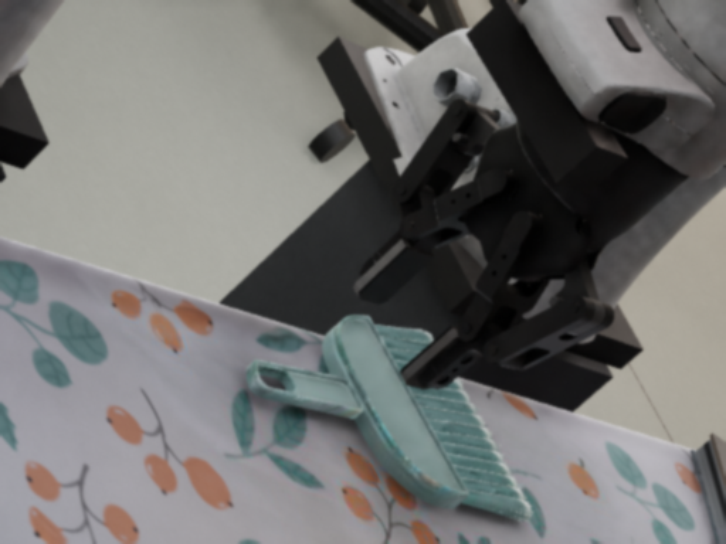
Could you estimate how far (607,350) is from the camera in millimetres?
1657

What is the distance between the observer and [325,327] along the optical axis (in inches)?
64.29

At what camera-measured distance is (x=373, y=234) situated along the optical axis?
5.330 feet

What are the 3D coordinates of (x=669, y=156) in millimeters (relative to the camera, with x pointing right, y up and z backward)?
(137, 52, -1233)

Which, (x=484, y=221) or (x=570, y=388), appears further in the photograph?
(x=570, y=388)

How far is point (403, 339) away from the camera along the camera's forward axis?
1.458 meters

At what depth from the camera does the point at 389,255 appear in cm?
133.2

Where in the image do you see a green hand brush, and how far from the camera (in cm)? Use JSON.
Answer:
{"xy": [441, 434], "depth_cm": 141.3}

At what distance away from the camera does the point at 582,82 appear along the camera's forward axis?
1187 millimetres

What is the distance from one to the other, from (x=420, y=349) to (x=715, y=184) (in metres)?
0.221

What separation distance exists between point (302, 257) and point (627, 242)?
0.667ft

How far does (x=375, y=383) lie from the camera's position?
4.581 feet

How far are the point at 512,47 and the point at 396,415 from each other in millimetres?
243

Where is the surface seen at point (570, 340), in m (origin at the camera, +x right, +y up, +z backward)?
(0.096, -0.032, -1.280)

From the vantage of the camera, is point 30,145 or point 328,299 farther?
point 328,299

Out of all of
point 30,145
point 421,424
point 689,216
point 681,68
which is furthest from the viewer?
point 689,216

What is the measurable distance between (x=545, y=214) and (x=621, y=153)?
3.32 inches

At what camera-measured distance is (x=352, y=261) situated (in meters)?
1.631
